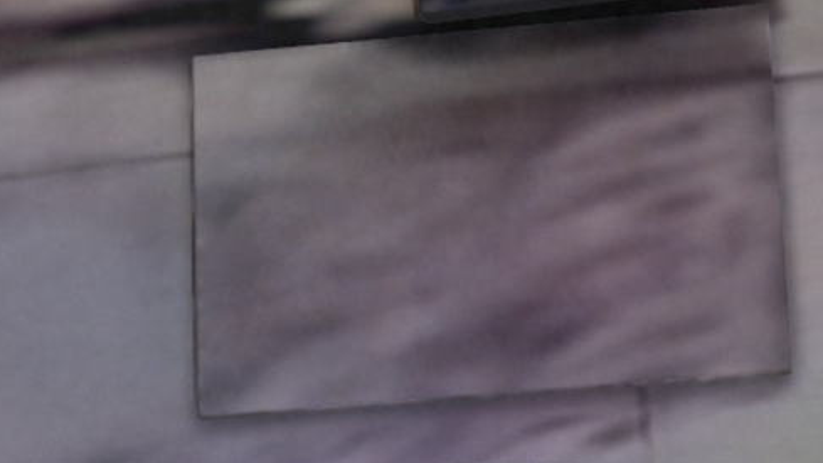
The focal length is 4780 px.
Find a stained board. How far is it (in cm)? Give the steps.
Position in the image: (579, 137)
Endpoints: (195, 235), (780, 189)
Size in the image = √((780 − 195)² + (235 − 189)²) = 587 px
Actual size ≈ 35.9 cm
Depth = focal length × actual size ÷ size in the image = 4780 × 35.9 ÷ 587 = 292.3 cm
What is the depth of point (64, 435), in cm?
292.4
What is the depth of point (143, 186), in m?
2.98
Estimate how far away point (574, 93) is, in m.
2.93
